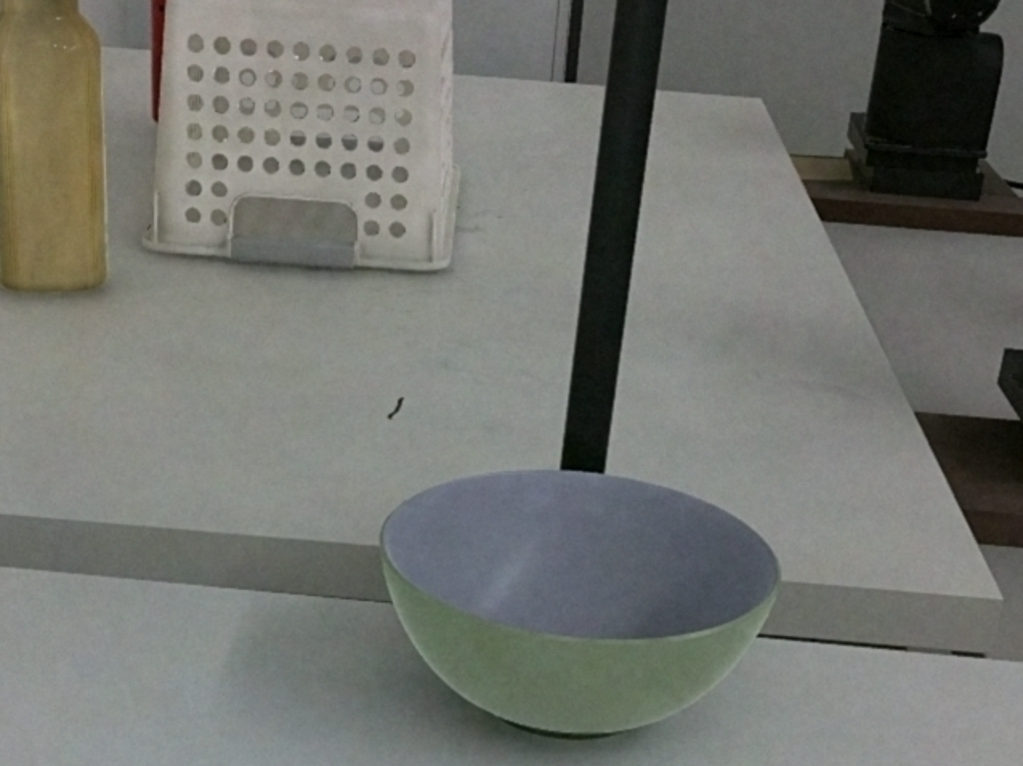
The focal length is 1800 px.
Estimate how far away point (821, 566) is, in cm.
72.4
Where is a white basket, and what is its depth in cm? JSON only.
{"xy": [199, 100], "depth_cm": 119.0}
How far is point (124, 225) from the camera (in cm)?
110.0
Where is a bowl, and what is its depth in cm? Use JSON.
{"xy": [590, 600], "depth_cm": 64.1}
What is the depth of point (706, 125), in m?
1.478
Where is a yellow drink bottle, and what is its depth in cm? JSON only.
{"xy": [42, 141], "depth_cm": 93.1}
